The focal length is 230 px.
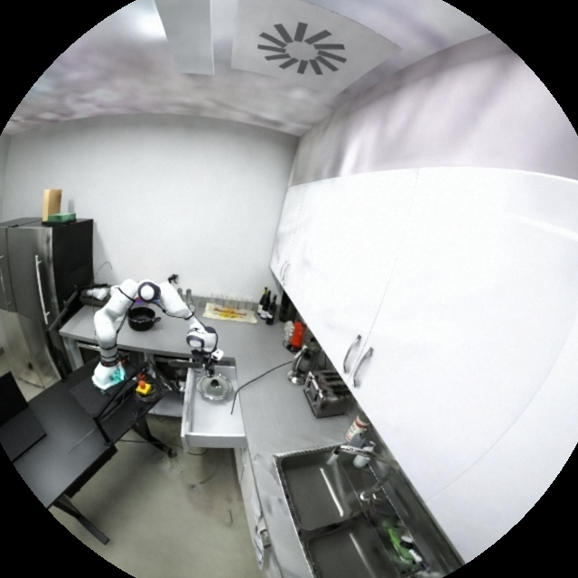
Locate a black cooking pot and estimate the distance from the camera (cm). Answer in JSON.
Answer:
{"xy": [144, 323], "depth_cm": 146.3}

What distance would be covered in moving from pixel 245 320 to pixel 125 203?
160.7 cm

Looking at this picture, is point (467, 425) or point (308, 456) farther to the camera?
point (308, 456)

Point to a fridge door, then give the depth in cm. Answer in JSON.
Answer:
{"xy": [43, 300], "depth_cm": 99.1}

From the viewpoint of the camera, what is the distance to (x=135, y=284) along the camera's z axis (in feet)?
3.178

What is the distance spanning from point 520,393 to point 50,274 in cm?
232.9

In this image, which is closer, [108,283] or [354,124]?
[354,124]

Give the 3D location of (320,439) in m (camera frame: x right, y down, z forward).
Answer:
(0.168, 0.809, 1.020)

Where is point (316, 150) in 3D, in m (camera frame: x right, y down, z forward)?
(0.191, -0.961, 1.353)

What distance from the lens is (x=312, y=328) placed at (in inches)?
44.67

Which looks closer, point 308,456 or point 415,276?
point 415,276

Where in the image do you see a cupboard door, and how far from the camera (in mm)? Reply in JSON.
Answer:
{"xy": [335, 327], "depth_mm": 929}

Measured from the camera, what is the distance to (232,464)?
57.80 inches

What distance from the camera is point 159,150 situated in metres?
1.503

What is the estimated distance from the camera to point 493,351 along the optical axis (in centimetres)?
30.8

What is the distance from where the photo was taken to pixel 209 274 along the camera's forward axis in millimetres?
2065

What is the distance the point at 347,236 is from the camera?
0.917 meters

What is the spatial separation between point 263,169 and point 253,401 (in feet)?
6.062

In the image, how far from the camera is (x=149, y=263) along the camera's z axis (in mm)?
1858

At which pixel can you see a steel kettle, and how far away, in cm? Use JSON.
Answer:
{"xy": [310, 355], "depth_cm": 139.8}

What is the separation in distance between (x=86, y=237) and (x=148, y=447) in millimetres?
1948
